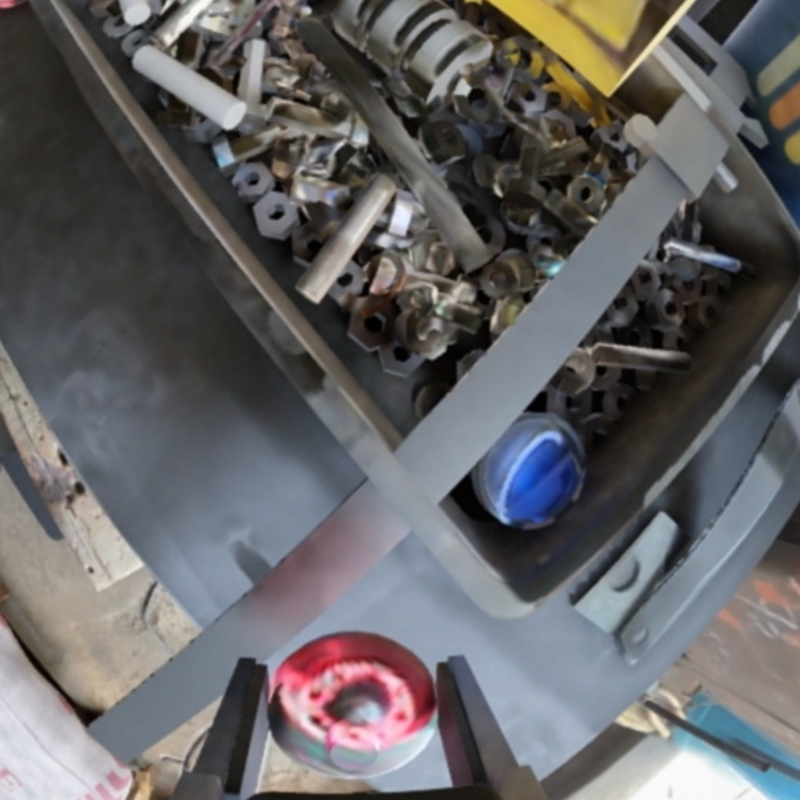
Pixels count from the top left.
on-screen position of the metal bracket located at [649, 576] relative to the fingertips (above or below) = above
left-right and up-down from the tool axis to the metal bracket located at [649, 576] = 13.5 cm right; 2.1 cm down
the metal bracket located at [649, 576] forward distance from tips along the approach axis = 7.2 cm
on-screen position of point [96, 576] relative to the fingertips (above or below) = above
